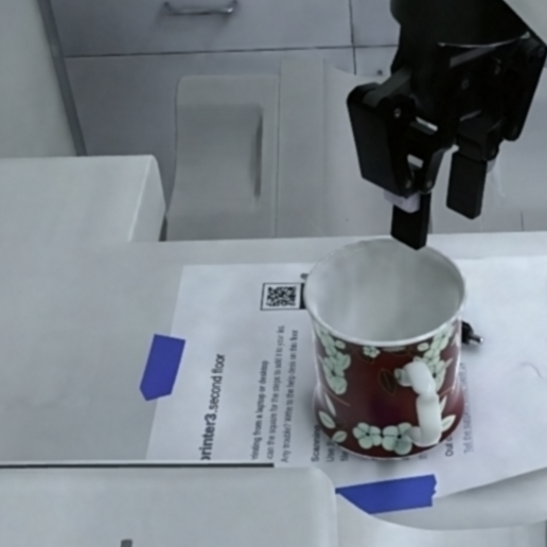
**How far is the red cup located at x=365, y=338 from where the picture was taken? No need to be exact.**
72 cm

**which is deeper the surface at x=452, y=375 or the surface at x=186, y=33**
the surface at x=186, y=33

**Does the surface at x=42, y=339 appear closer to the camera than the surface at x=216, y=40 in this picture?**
yes

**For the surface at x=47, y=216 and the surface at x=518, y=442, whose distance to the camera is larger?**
the surface at x=47, y=216

